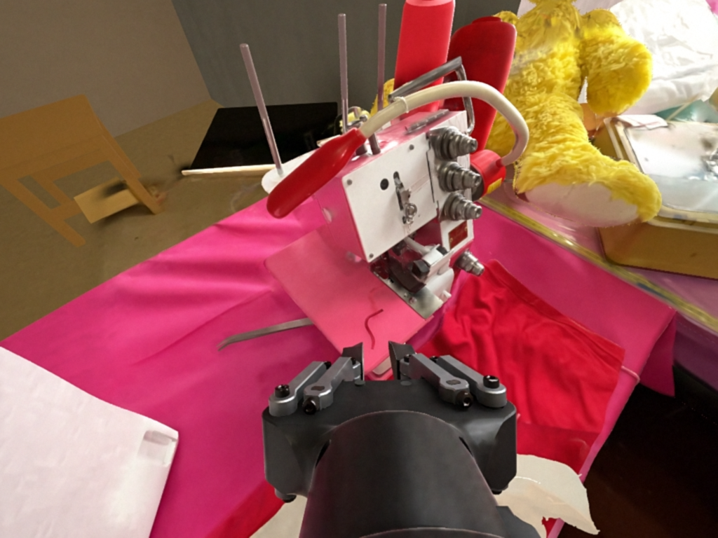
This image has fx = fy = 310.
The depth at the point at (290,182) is 218 mm.
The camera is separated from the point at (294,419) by 108 mm.
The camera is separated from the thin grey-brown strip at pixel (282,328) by 368 mm.
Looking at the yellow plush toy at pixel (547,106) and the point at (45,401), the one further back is the yellow plush toy at pixel (547,106).
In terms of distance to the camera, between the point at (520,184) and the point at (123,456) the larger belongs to the point at (520,184).
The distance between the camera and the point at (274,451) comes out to 107 mm.
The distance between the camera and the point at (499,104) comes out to 203 mm.
